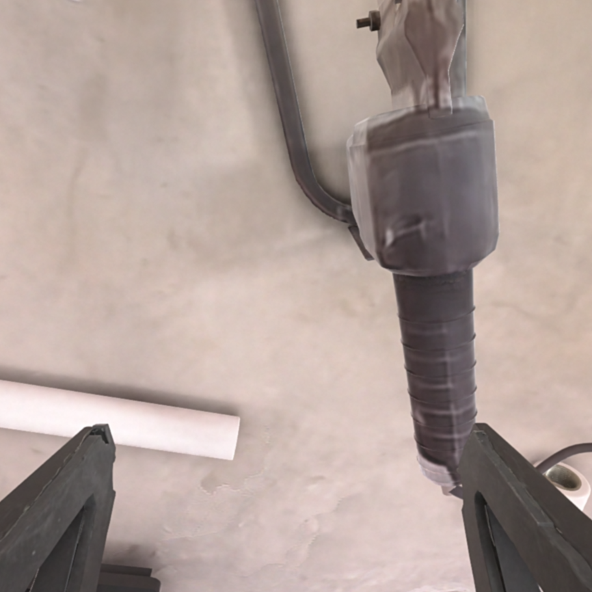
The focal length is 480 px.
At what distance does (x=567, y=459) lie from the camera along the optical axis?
396mm

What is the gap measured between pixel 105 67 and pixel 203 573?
41.5cm

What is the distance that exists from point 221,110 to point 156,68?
4.0 cm

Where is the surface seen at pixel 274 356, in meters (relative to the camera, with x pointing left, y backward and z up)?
(0.015, -0.343, -0.043)

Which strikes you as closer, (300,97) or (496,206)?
(496,206)

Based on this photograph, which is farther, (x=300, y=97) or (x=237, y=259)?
(x=237, y=259)

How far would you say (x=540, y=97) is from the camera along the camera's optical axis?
28.2 centimetres

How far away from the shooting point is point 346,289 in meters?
0.325

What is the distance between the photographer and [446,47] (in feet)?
0.531

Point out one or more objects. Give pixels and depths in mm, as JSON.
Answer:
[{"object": "long white pipe", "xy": [64, 410], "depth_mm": 321}]

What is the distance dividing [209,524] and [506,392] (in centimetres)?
27.0

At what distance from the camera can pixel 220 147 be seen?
0.285 meters

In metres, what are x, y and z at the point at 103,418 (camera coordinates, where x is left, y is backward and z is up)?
(0.132, -0.324, -0.084)

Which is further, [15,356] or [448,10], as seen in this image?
[15,356]

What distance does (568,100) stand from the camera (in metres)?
0.284

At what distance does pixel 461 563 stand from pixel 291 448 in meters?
0.215

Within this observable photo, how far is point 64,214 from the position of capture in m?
0.296

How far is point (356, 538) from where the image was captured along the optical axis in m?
0.422
